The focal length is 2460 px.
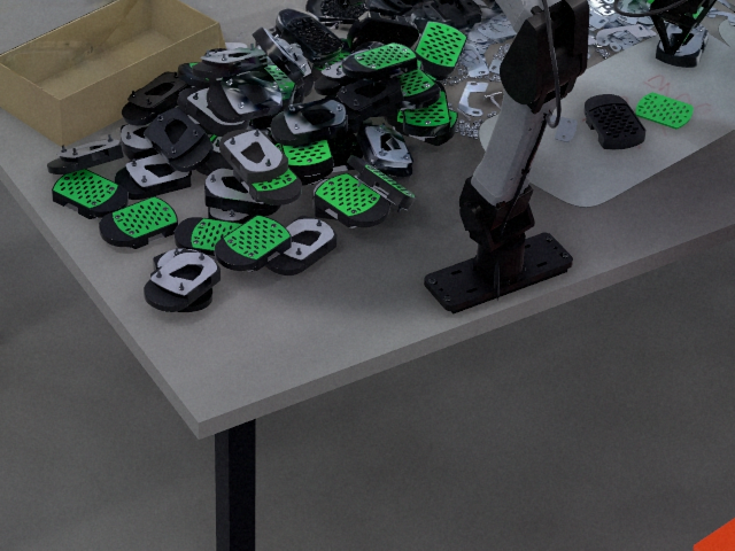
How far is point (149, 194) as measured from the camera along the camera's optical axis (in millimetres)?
3399

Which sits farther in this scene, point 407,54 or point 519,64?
point 407,54

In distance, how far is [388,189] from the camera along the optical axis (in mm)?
3346

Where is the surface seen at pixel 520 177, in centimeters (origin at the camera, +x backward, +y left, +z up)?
(-315.6, -19.6, 12.6)

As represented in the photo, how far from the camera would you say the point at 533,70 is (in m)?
2.97

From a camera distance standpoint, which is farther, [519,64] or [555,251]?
[555,251]

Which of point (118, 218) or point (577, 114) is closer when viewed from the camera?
point (118, 218)

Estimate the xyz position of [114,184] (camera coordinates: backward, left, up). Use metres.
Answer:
(-3.391, 0.349, 0.126)

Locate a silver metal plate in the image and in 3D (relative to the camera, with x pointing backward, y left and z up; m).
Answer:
[636, 33], at (-3.715, -0.406, 0.364)

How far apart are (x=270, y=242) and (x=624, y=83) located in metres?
0.67

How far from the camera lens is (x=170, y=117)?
11.317 feet

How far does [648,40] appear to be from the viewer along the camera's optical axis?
3.72m

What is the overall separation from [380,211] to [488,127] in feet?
0.95

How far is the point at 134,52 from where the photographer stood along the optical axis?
3.65m

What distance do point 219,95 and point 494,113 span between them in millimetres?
418

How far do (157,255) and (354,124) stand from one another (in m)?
0.35

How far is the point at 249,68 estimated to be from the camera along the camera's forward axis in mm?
3437

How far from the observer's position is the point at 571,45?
9.887 feet
